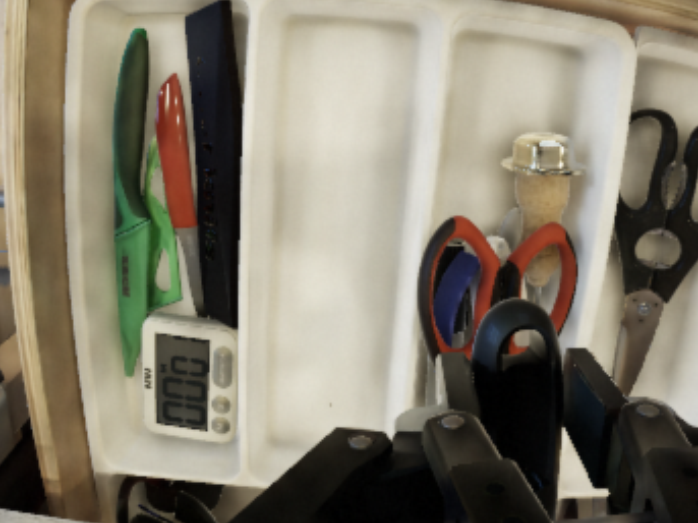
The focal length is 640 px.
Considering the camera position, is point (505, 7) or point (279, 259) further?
point (279, 259)

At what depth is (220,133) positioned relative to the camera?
1.070 feet

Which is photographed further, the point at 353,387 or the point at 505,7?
the point at 353,387

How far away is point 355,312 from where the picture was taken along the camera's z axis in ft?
1.238

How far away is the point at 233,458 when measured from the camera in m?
0.377

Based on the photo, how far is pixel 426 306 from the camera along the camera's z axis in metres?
0.313

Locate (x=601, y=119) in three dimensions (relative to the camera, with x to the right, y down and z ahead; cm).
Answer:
(13.1, -7.8, 31.4)

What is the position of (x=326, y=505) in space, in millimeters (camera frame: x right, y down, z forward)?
(-4, 40, 99)

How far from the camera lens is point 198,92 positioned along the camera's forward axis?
0.333 m

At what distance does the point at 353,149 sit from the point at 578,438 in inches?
9.41

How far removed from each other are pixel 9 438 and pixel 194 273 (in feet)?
0.492

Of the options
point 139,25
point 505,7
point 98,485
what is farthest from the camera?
point 98,485

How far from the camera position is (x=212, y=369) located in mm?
369

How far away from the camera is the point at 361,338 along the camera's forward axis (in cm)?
38.1

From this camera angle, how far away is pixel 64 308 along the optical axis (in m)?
0.325

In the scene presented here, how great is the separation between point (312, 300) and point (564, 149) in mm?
167

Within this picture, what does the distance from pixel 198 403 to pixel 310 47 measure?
0.218 metres

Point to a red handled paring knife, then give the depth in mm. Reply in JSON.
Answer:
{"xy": [182, 173], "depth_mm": 348}
